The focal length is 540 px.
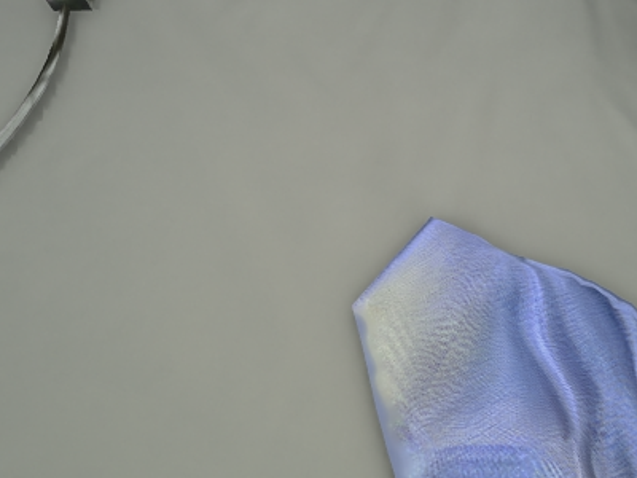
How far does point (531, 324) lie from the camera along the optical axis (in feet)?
0.775

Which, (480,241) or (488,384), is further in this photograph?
(480,241)

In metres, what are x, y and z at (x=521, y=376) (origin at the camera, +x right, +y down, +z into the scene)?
(0.088, 0.060, 0.219)

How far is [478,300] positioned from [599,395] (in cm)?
6.5

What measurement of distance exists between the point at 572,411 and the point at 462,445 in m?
0.048

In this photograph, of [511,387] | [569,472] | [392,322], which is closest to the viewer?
[569,472]

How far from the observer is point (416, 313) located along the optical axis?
24.0 cm

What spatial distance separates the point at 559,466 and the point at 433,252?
10.5 cm

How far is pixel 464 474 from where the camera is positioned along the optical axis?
8.05 inches

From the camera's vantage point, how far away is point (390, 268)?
0.847ft

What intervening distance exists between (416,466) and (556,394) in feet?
0.214

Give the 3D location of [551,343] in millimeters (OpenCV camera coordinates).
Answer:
(107, 48, 230)

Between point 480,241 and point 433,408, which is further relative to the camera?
point 480,241

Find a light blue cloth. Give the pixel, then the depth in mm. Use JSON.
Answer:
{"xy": [491, 421], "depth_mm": 211}

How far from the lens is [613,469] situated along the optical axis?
203 millimetres

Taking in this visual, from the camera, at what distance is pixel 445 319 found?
23.6 cm

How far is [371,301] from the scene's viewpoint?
24.8 cm

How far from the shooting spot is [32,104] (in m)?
0.325
